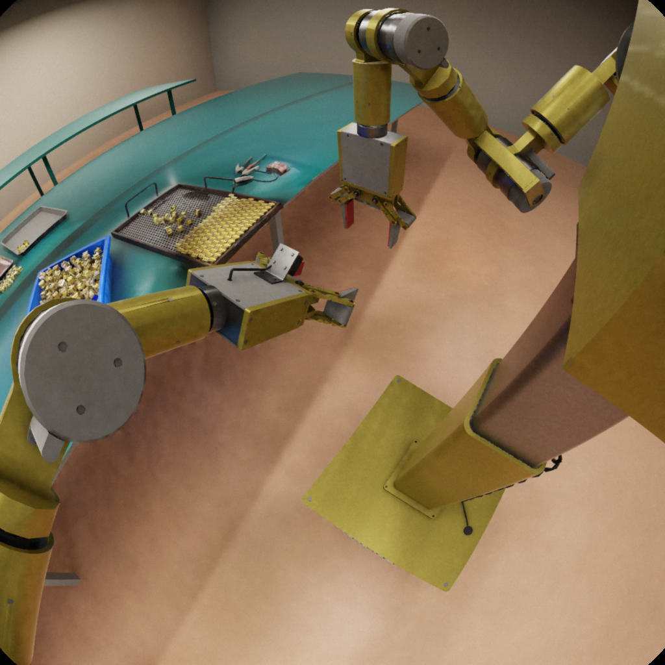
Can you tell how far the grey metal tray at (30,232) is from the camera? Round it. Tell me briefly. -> About 81 cm.
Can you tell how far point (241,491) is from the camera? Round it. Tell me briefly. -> About 103 cm.
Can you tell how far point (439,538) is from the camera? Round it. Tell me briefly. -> About 71 cm.
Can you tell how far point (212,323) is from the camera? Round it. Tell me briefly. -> About 25 cm.
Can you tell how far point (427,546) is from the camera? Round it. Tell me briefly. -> About 70 cm.
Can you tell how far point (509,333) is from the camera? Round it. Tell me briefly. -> About 146 cm.
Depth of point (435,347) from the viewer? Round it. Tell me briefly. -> 140 cm or so.
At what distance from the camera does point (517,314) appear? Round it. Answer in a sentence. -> The camera is 153 cm from point (517,314).
